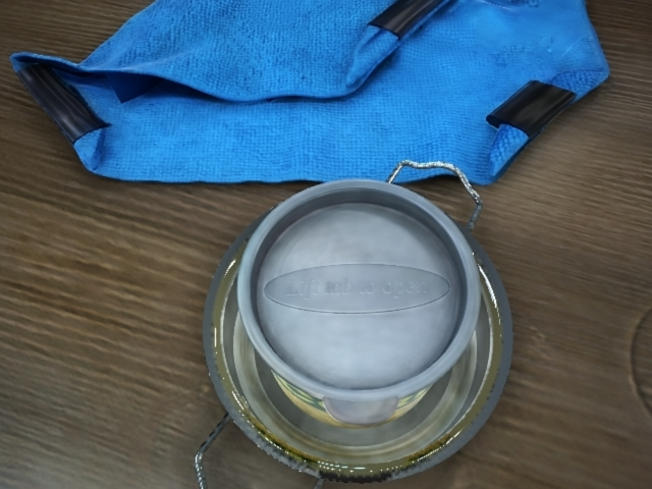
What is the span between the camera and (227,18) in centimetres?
26.3

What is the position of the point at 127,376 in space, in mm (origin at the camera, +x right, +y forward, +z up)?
(-75, 186, -50)

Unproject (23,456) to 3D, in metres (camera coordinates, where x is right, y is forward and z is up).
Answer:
(-0.107, 0.174, -0.076)

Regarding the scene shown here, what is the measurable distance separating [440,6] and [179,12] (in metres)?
0.133

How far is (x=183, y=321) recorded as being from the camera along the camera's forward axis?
19.5 cm

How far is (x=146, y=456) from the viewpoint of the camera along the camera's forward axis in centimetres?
17.3

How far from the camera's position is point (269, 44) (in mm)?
253

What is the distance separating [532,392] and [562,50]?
16.6cm

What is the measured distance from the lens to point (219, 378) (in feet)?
0.507

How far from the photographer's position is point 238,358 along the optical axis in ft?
0.605

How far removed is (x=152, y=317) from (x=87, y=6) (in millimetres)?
197

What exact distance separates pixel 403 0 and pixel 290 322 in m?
0.191

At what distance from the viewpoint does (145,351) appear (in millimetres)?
190

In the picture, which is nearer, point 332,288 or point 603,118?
point 332,288

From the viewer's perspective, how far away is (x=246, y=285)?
137 millimetres

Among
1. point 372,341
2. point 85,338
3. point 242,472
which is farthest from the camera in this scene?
point 85,338

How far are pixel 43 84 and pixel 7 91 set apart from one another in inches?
1.40

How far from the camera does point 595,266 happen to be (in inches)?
7.91

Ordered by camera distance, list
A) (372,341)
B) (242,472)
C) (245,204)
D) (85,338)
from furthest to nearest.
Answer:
1. (245,204)
2. (85,338)
3. (242,472)
4. (372,341)

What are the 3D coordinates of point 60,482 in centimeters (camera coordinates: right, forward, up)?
(-9.2, 17.0, -8.2)

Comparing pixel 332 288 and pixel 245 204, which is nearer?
pixel 332 288

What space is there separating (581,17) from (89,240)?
0.843ft

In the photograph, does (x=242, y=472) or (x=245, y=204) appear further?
(x=245, y=204)
